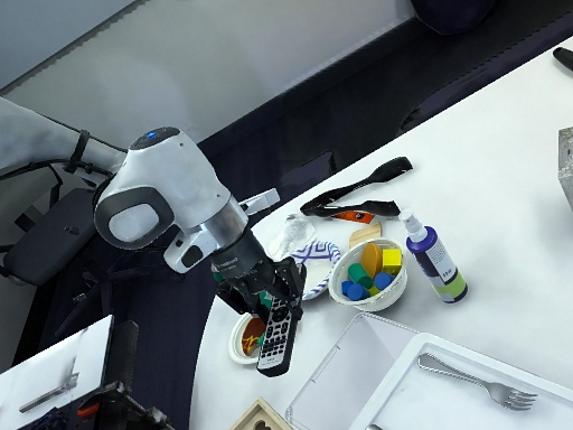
**Calculate the distance from the white rectangular panel at pixel (46,388) to the spot at pixel (439,186). Answer in cm. Just the number.**
84.0

**Of the two, the spot at pixel (156,217) and the white rectangular panel at pixel (46,388), which one is farther back?**
white rectangular panel at pixel (46,388)

**is the spot at pixel (62,267) closer than 200 cm to the camera
(yes/no)**
no

**Can you tell me which is farther away, the spot at pixel (24,417) or the remote at pixel (275,363)?**
spot at pixel (24,417)

